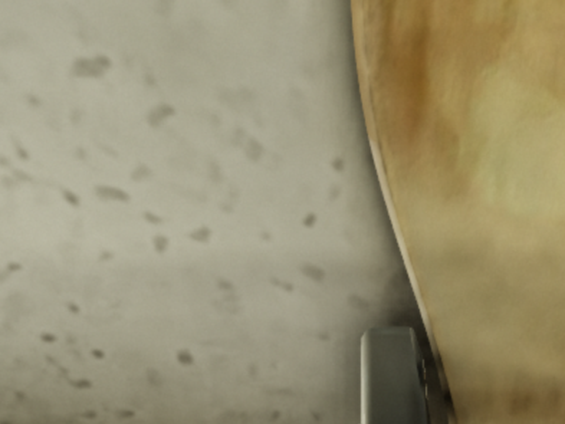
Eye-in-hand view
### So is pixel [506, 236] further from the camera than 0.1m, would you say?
yes

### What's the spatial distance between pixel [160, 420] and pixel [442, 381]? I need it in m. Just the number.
0.043

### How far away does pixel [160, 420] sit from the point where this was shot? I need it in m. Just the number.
0.176

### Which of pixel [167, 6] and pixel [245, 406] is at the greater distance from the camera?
pixel [245, 406]

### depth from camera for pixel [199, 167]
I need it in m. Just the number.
0.156

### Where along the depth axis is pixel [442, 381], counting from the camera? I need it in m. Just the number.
0.160

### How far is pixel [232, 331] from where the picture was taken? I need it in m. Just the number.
0.168

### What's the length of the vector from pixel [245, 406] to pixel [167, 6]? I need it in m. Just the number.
0.061

